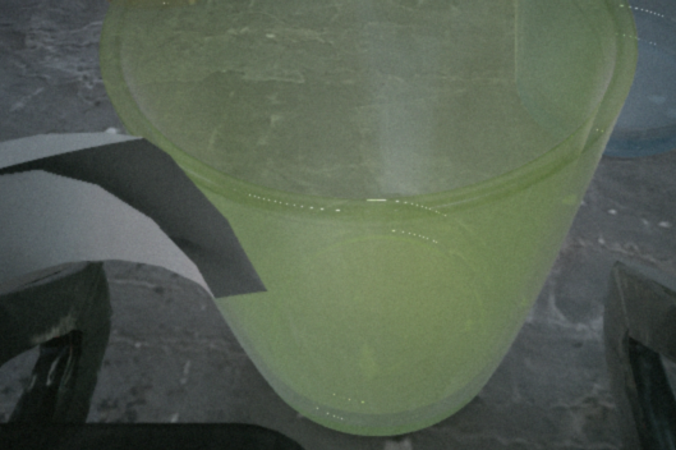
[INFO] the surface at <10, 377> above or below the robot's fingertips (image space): below
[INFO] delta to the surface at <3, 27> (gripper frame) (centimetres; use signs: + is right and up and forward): [-13, 1, 15]
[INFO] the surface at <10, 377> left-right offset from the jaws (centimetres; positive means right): -8
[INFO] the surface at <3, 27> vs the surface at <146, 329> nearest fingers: surface at <146, 329>
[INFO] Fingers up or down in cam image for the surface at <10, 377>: down
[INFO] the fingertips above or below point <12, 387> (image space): above
